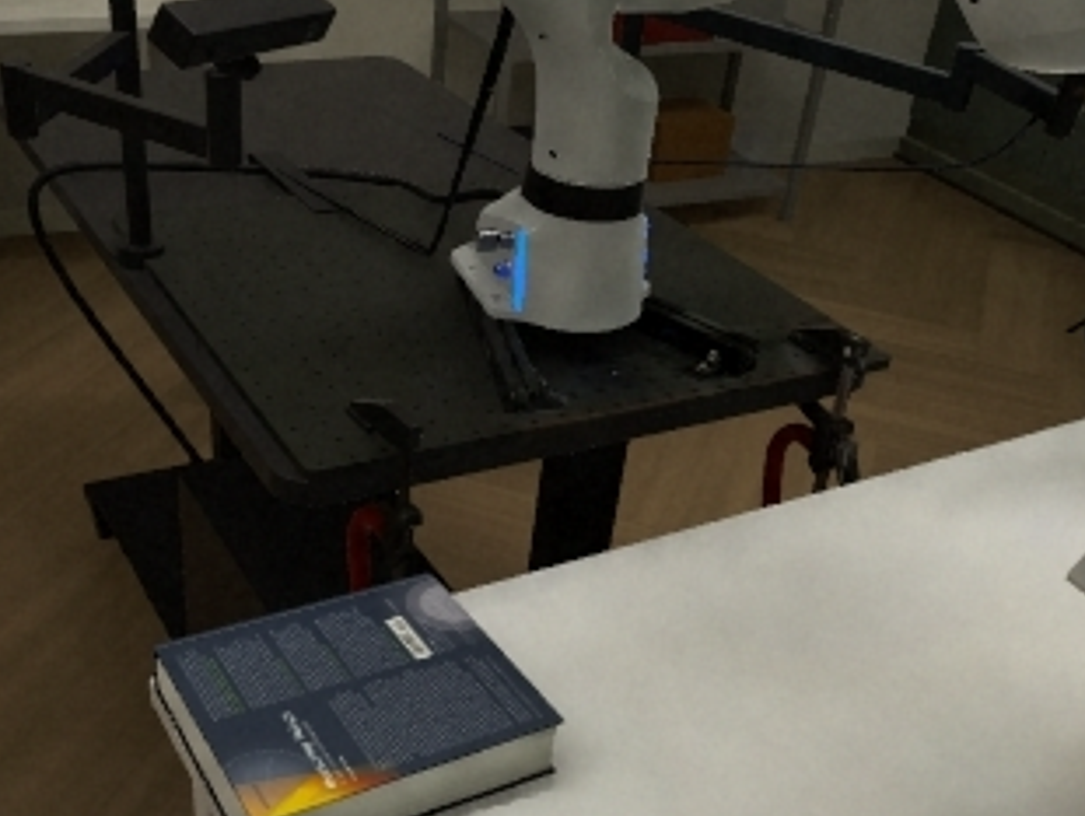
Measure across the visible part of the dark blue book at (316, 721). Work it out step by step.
True size ≈ 24.2 cm
Endpoints: (196, 764), (506, 656)
Apparent size = sqrt((506 - 196)^2 + (764 - 656)^2) = 328 px
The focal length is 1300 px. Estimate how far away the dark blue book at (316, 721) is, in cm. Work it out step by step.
Distance = focal length * true size / apparent size = 1300 * 24.2 / 328 = 95.9 cm
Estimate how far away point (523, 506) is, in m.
2.56
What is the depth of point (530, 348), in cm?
129.9
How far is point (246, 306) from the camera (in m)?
1.33
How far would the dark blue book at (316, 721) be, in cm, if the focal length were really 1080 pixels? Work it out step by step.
Distance = focal length * true size / apparent size = 1080 * 24.2 / 328 = 79.7 cm
